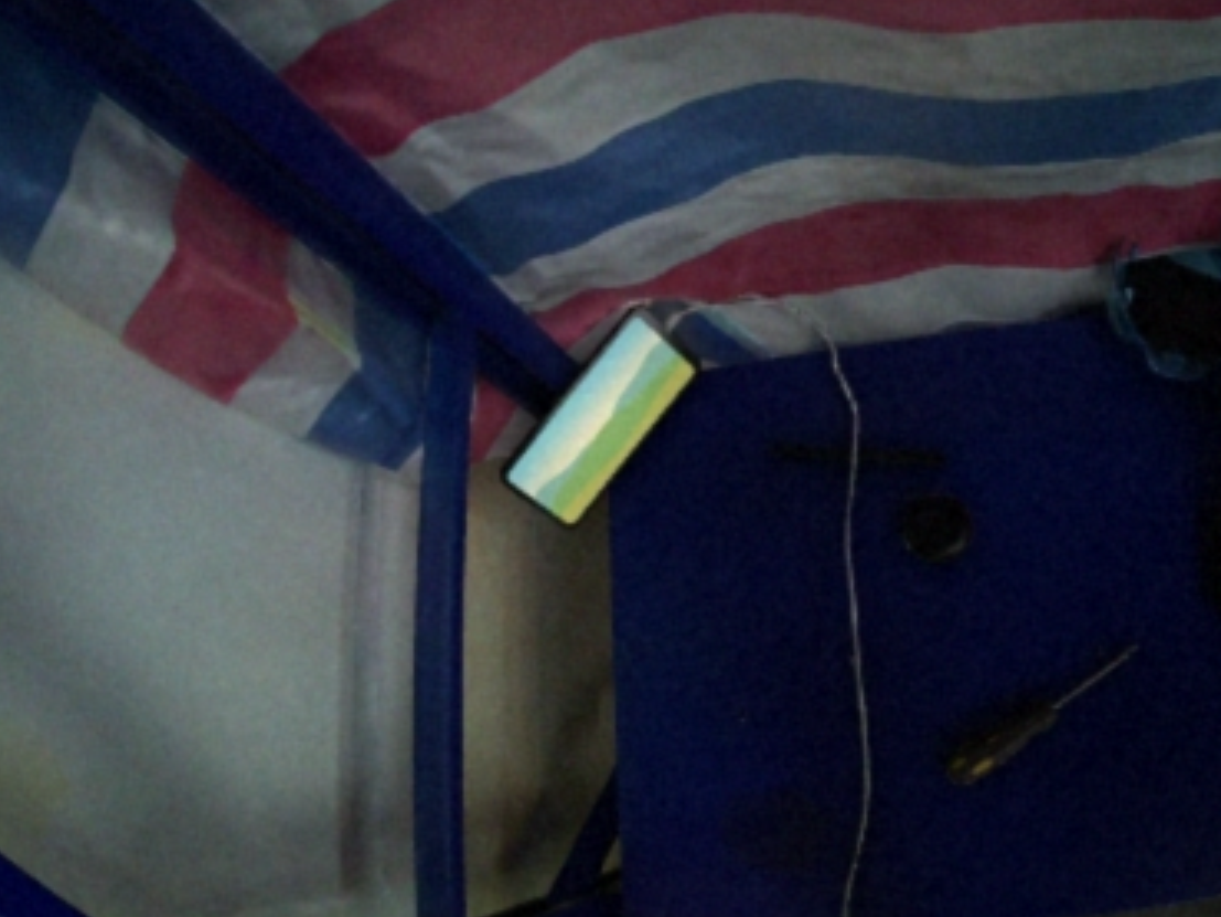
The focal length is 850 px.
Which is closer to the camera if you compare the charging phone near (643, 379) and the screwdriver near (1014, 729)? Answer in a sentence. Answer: Of the charging phone near (643, 379) and the screwdriver near (1014, 729), the camera is closer to the screwdriver.
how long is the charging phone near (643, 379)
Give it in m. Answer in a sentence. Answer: A ruler laid along the charging phone near (643, 379) would read about 0.160m.
